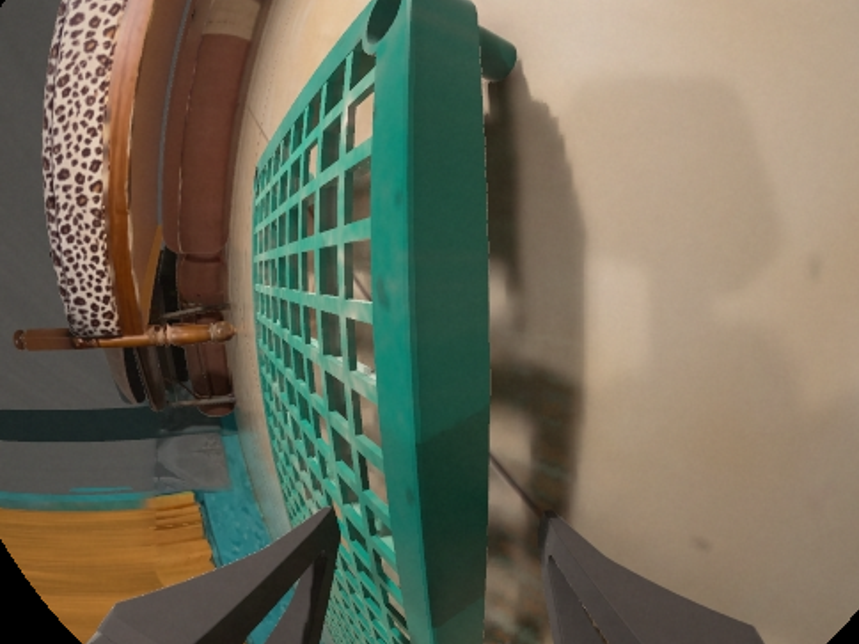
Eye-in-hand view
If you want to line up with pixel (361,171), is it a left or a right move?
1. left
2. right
1.
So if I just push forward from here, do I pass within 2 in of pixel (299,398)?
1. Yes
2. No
2.
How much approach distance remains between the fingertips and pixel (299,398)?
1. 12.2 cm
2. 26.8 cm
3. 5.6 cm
3.
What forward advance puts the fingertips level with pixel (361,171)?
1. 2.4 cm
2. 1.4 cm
1.
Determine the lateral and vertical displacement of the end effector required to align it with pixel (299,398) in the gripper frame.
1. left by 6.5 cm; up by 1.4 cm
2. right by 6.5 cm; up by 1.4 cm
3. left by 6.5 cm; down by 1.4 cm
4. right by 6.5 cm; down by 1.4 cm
1.
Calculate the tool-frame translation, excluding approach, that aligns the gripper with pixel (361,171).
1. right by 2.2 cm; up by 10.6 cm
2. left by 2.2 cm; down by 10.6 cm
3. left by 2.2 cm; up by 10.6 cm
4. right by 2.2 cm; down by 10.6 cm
3.
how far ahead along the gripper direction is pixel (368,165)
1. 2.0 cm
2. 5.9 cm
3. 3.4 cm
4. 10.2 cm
1.
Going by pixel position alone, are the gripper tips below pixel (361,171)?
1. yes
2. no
1.
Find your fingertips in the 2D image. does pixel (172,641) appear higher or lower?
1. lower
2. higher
1.
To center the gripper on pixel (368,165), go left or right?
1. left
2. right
1.
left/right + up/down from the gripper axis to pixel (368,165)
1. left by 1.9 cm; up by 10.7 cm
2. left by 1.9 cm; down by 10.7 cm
1.
